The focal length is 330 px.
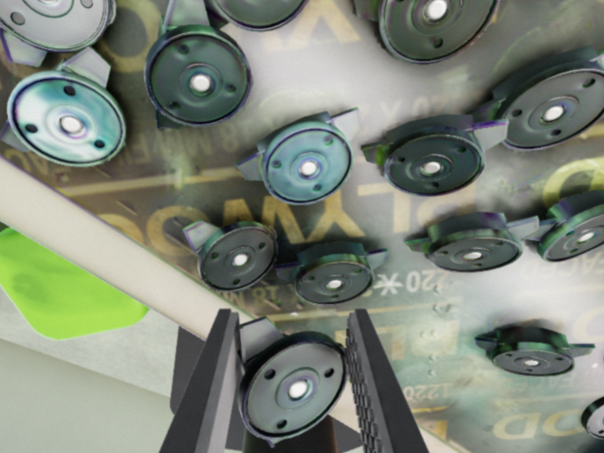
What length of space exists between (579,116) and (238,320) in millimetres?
171

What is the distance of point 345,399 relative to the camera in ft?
0.80

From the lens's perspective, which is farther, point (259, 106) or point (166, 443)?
point (259, 106)

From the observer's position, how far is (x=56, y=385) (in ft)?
4.03

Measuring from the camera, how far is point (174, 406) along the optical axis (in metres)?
0.70

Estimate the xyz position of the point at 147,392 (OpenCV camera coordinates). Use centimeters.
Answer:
(-59.5, 63.9, 125.9)

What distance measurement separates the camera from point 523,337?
0.21m

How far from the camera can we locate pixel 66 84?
13.2cm

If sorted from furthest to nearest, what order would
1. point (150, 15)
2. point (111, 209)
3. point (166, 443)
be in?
point (111, 209) → point (150, 15) → point (166, 443)

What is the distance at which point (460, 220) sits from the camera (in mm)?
174

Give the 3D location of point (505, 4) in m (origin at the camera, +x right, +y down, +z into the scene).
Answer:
(0.088, -0.096, 0.145)

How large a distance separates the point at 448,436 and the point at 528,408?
0.06 m

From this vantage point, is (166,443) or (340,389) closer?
(166,443)

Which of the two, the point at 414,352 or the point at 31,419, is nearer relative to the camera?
the point at 414,352

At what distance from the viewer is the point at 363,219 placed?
186mm

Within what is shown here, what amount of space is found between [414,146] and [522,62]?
0.07 meters

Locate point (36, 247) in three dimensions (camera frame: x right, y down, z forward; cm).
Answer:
(-42.7, 3.3, 51.7)

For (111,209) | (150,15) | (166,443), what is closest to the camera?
(166,443)

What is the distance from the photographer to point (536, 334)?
0.692 feet

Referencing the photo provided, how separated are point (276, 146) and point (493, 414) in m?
0.26

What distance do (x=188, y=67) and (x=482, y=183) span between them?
0.510 feet

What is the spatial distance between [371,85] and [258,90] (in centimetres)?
5.3

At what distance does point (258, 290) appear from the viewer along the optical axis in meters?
0.20
